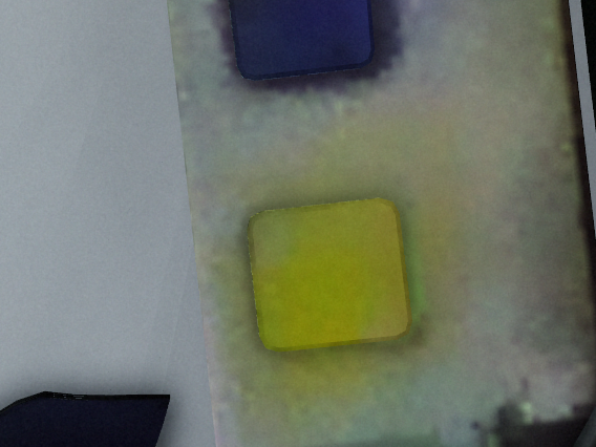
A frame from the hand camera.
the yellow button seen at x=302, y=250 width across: 0.027 m
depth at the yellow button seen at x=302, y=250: 0.213 m
